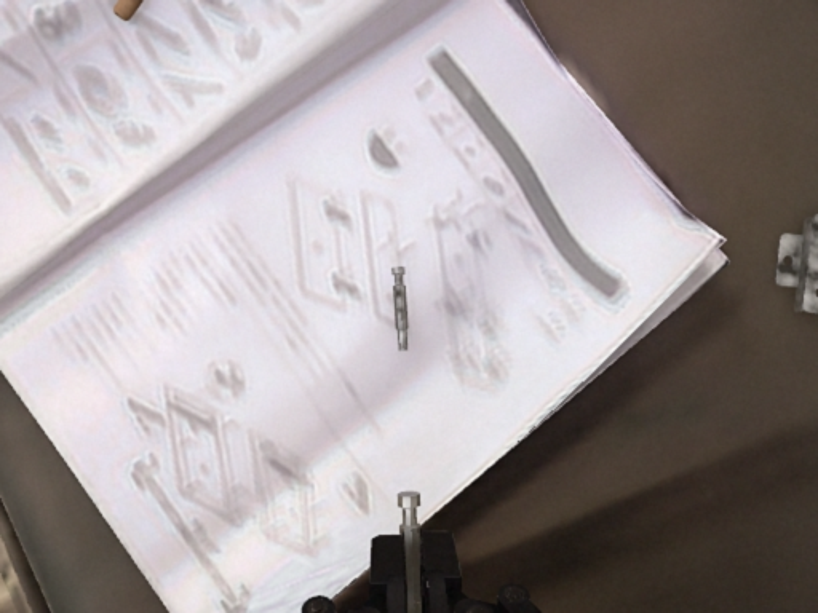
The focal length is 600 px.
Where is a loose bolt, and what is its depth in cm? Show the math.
Pixel: (401, 297)
Endpoints: (398, 266), (403, 350)
Size in the image = √((403 − 398)² + (350 − 266)²) = 84 px
True size ≈ 3.8 cm
Distance = focal length × true size / size in the image = 600 × 3.8 / 84 = 27.1 cm
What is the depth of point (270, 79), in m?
0.282
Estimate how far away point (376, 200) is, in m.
0.280
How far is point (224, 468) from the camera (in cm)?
27.1
